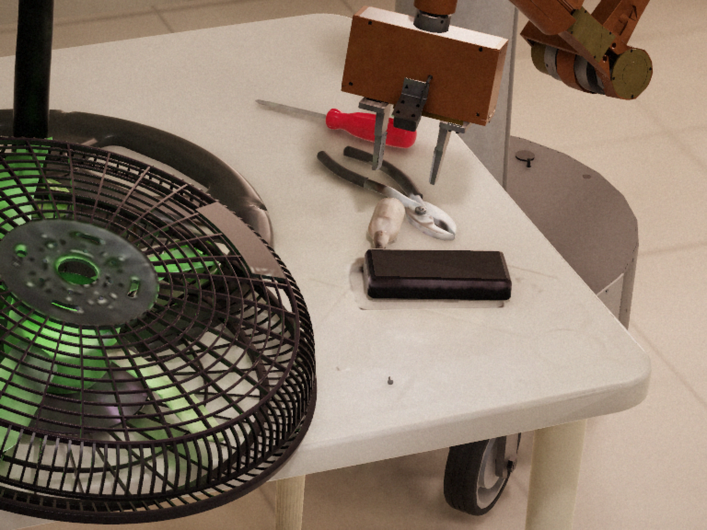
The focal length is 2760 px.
The fan guard at (x=94, y=512) to the round fan grille at (x=114, y=273), how far (m)?
0.27m
Tell me the distance between the camera and the small beige bottle at (x=391, y=220). (Unit: m)
2.90m
What's the camera depth reading for the pliers (m)?
2.95m
depth of the red screwdriver at (x=345, y=120)
(Unit: m)
3.10m
